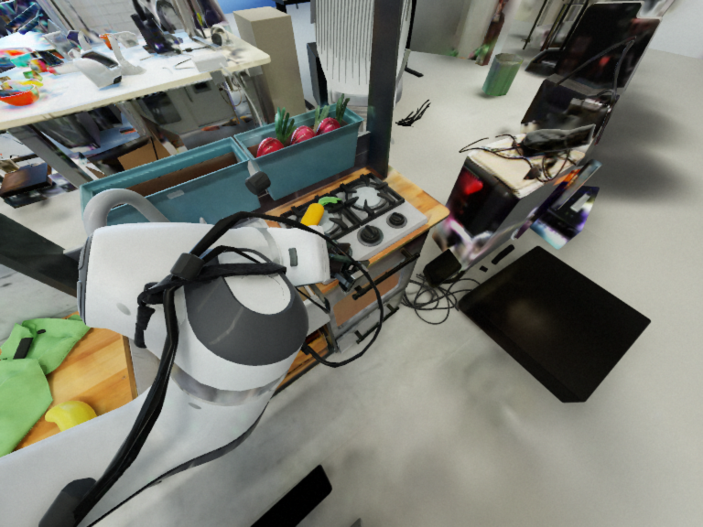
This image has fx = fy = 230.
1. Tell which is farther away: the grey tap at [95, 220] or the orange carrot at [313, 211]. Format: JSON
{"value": "orange carrot"}
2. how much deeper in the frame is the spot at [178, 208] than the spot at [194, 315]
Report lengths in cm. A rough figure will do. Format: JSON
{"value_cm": 27}
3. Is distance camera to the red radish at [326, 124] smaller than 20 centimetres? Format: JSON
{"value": false}
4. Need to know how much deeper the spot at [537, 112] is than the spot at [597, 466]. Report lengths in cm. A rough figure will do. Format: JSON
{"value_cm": 46}
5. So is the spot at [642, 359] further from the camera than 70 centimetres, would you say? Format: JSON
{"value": true}
